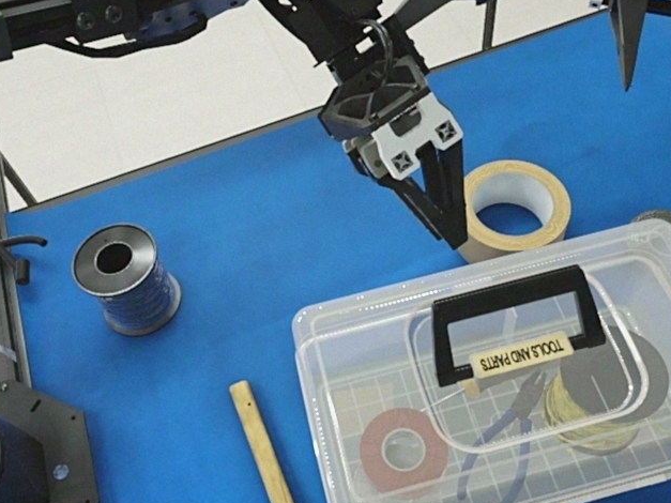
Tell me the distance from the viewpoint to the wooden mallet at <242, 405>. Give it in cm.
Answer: approximately 64.7 centimeters
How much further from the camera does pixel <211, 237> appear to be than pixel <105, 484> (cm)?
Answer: approximately 14.0 centimeters
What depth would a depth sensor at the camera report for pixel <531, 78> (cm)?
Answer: approximately 85.3 centimeters
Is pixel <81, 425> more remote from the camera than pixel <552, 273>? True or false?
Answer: true
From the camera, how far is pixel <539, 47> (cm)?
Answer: approximately 88.1 centimeters
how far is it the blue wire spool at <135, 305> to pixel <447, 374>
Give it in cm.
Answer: approximately 31.9 centimeters
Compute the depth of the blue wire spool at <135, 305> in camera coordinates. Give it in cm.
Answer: approximately 67.1 centimeters
